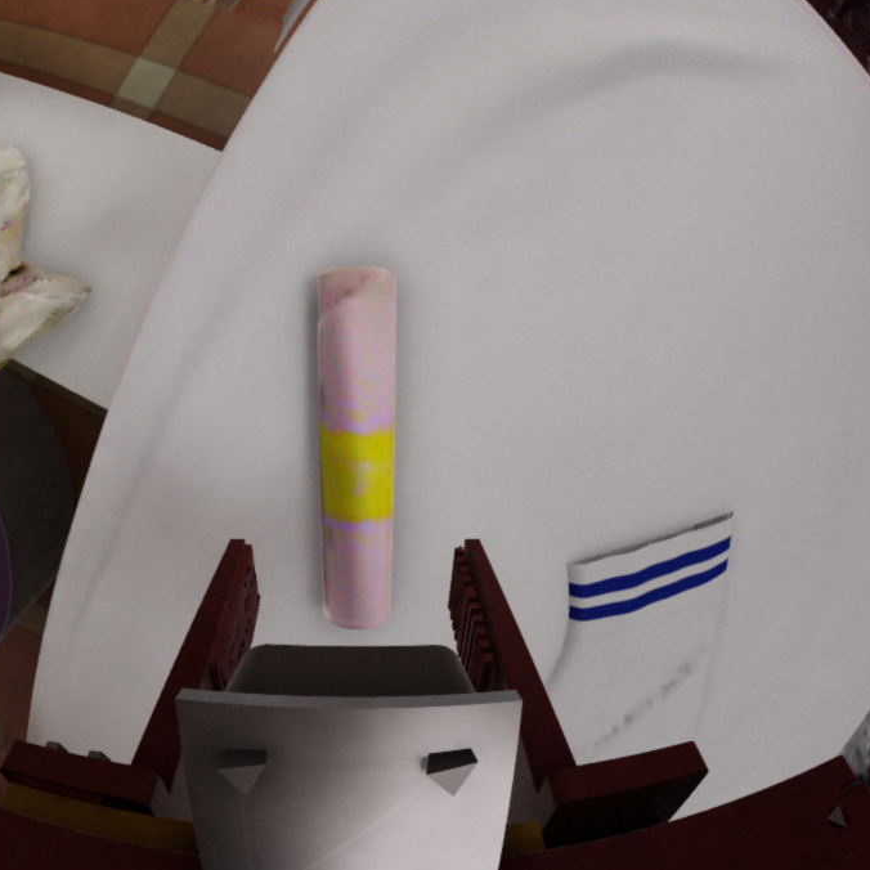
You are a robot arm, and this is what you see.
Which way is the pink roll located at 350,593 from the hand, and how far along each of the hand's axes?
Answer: left: 0.2 centimeters, down: 6.0 centimeters, forward: 6.4 centimeters
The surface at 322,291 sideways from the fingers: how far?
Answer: left: 1.3 centimeters
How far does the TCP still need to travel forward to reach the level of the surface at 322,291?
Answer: 9.3 centimeters
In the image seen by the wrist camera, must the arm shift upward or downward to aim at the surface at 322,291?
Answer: up
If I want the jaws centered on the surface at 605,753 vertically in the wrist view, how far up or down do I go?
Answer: down: 21.7 centimeters
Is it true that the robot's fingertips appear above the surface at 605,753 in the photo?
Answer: yes
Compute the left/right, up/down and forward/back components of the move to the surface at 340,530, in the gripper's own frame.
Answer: left: 0.6 centimeters, down: 3.1 centimeters, forward: 7.0 centimeters
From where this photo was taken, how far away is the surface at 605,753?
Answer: 28.4 centimeters
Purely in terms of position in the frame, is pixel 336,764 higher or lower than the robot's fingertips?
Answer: lower
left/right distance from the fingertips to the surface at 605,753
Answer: right: 16.6 centimeters
